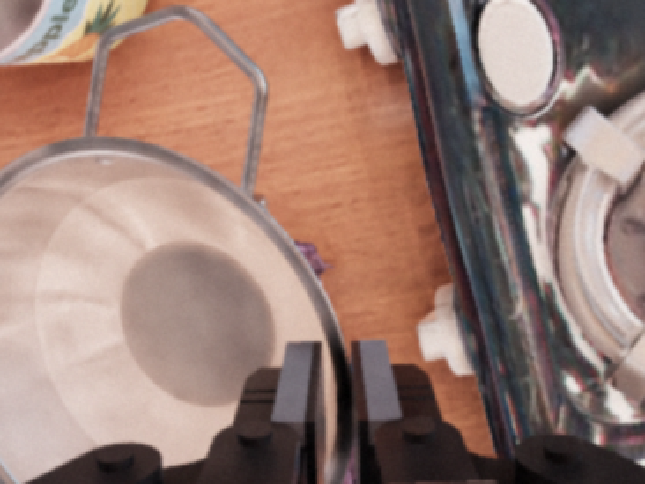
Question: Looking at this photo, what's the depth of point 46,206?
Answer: 18.1 centimetres

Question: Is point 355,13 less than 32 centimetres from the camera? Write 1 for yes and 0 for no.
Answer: 1

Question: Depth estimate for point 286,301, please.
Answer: 18.1 centimetres

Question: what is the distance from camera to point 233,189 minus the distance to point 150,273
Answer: -4.7 centimetres

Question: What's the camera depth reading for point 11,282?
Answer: 19.0 centimetres

